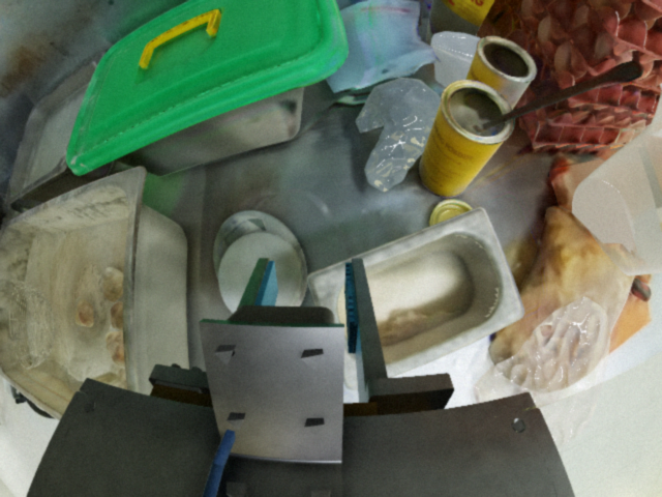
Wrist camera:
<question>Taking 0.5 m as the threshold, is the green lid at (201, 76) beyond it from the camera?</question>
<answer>No</answer>
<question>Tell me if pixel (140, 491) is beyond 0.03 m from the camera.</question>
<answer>Yes</answer>
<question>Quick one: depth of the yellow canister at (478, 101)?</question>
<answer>About 0.243 m</answer>
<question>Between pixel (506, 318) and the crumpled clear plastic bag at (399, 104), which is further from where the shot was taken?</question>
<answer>The crumpled clear plastic bag at (399, 104)</answer>
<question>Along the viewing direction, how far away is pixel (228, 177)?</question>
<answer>About 0.393 m</answer>
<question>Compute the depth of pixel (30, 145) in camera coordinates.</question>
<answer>About 0.390 m</answer>
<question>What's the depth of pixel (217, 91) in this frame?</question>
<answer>About 0.241 m</answer>
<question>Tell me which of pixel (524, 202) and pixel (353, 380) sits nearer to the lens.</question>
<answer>Pixel (353, 380)</answer>
